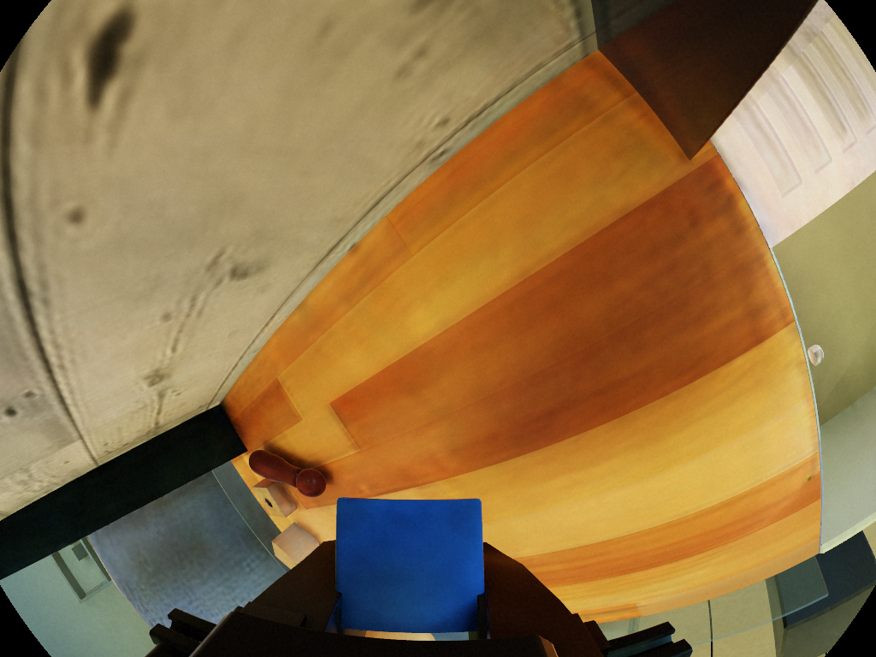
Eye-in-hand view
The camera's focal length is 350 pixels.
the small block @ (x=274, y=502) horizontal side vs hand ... left
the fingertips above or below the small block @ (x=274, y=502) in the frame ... below
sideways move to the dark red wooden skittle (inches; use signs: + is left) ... +3.4
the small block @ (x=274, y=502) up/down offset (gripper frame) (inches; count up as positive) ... -2.1
